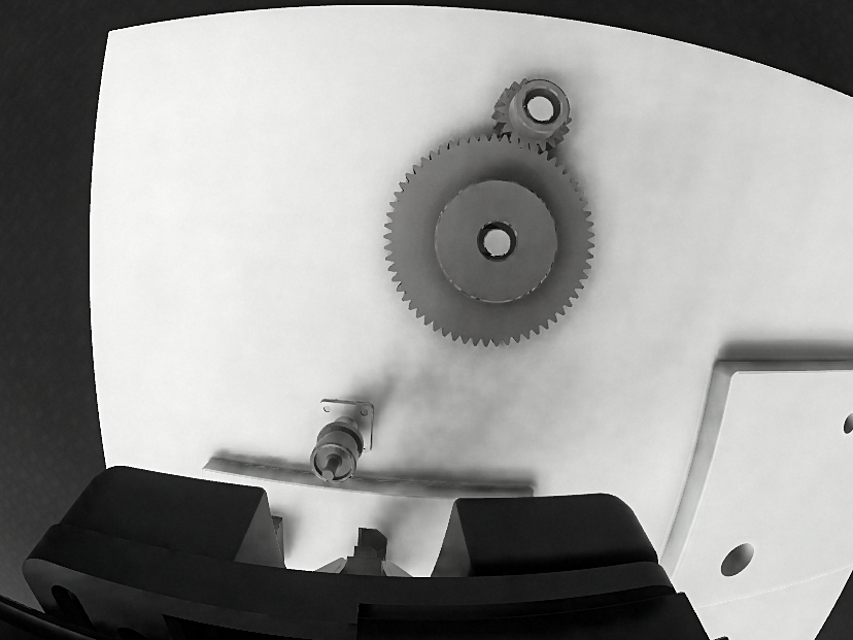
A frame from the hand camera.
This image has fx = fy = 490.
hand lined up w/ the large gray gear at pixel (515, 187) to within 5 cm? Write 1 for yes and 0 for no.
0
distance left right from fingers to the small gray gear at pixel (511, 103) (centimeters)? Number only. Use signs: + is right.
+4.2
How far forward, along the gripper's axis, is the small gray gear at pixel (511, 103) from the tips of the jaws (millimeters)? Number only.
33
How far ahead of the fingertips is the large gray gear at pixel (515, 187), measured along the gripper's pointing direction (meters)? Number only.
0.023
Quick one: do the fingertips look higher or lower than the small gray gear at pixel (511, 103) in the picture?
lower
